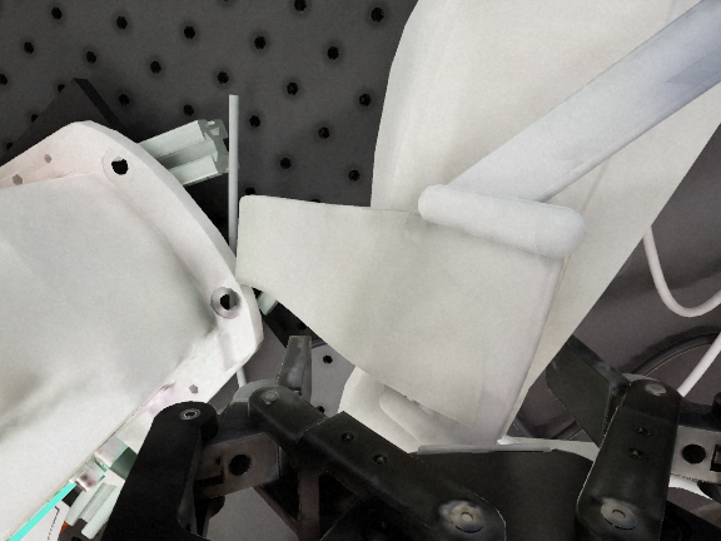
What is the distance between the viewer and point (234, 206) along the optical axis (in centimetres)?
21.3

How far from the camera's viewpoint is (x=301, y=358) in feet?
0.453

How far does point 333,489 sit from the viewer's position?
0.311ft

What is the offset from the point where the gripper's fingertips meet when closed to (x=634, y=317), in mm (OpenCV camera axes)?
(120, -4, 62)

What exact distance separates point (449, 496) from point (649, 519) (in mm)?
32

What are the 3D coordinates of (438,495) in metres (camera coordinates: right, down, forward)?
(0.013, 0.039, 0.077)

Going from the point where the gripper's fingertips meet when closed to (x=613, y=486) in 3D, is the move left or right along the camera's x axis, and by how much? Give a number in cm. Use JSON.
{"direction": "right", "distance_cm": 2.1}

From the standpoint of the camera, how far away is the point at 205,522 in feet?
0.337

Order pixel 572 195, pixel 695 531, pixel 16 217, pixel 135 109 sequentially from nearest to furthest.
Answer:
pixel 695 531 < pixel 572 195 < pixel 16 217 < pixel 135 109

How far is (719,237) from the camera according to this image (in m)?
0.217

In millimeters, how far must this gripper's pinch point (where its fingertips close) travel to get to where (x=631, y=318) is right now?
134

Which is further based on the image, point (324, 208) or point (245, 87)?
point (245, 87)

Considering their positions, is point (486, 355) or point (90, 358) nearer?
point (486, 355)

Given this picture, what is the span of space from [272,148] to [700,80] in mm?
182

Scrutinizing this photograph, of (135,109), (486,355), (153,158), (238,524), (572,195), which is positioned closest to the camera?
(486,355)

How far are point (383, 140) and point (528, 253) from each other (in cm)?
7.6

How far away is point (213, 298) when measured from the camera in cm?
21.8

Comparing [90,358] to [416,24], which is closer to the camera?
[416,24]

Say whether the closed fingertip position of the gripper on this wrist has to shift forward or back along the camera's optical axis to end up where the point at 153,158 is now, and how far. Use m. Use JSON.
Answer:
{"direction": "forward", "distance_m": 0.034}

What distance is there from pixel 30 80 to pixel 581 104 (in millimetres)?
273

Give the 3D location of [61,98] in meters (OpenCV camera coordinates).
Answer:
(-0.139, -0.080, 0.206)

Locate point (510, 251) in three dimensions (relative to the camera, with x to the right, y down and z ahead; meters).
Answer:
(0.031, -0.004, 0.093)

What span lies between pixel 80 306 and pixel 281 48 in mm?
143

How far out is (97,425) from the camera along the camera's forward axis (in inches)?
6.89

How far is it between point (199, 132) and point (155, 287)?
73 mm

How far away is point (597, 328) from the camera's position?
241mm

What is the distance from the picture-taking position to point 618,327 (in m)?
0.239
